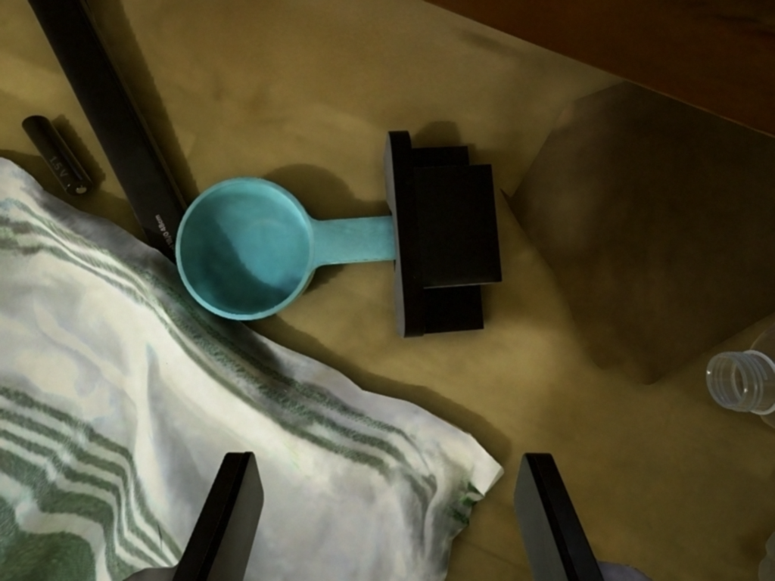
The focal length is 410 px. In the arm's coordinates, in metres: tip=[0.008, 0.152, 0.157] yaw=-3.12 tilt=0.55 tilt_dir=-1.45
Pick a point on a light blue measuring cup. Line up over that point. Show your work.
Light blue measuring cup: pixel (249, 236)
Spot straight below the gripper: (399, 382)
Gap right in the picture ≈ -0.086 m
Gap up in the picture ≈ 0.083 m
Picture right, in the arm's axes = (cos(yaw), sin(yaw)) = (cos(-3.12), sin(-3.12)) = (-1.000, -0.022)
Picture up, in the arm's axes = (-sin(yaw), cos(yaw)) = (0.022, -1.000)
Move = gap right × picture right + gap up × picture up = -0.086 × (-1.000, -0.022) + 0.083 × (0.022, -1.000) = (0.088, -0.081) m
Target = tip + move = (0.008, 0.152) + (0.088, -0.081) = (0.096, 0.071) m
Distance to move = √(0.088² + (-0.081)²) = 0.120 m
Lined up to begin with (within 0.02 m)? 0.120 ≥ 0.02, so no
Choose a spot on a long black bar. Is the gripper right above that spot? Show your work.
Long black bar: pixel (128, 163)
Spot straight below the gripper: (399, 382)
Gap right in the picture ≈ -0.150 m
Gap up in the picture ≈ 0.122 m
Picture right, in the arm's axes = (cos(yaw), sin(yaw)) = (cos(-3.12), sin(-3.12)) = (-1.000, -0.022)
Picture up, in the arm's axes = (-sin(yaw), cos(yaw)) = (0.022, -1.000)
Move = gap right × picture right + gap up × picture up = -0.150 × (-1.000, -0.022) + 0.122 × (0.022, -1.000) = (0.153, -0.119) m
Target = tip + move = (0.008, 0.152) + (0.153, -0.119) = (0.161, 0.033) m
Distance to move = √(0.153² + (-0.119)²) = 0.194 m
Lined up (within 0.02 m)? 0.194 ≥ 0.02, so no
